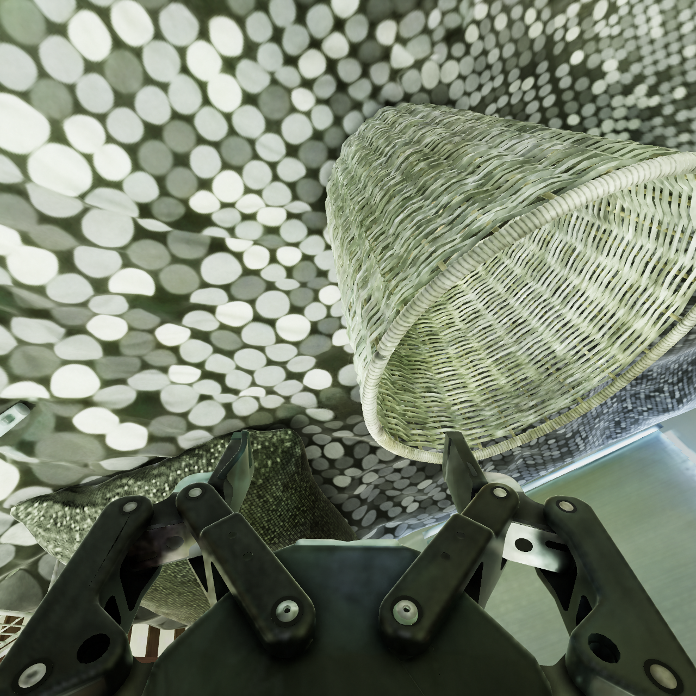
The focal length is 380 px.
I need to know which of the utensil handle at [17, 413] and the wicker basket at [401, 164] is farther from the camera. My answer is the utensil handle.
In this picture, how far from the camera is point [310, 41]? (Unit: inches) The camera is 13.0 in from point [310, 41].
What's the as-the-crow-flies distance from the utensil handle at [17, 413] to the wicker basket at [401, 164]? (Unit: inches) Straight line: 22.6 in.
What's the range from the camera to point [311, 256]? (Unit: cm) It's 47.3 cm away.
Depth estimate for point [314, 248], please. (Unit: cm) Somewhere near 45.9 cm.
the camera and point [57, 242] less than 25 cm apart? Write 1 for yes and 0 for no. 0
